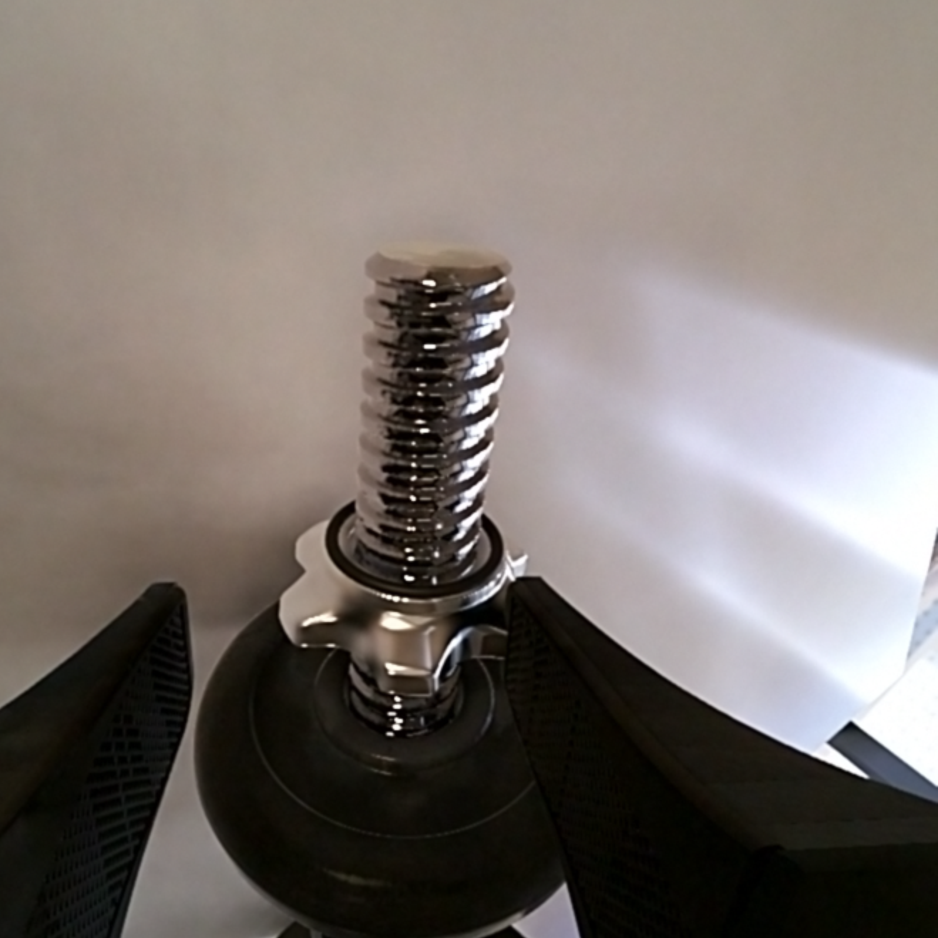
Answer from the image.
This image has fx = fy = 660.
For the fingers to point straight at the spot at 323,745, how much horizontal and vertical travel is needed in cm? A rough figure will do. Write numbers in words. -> left one centimetre, then down three centimetres
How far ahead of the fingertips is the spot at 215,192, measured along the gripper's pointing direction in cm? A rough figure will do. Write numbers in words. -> four centimetres
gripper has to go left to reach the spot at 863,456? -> no
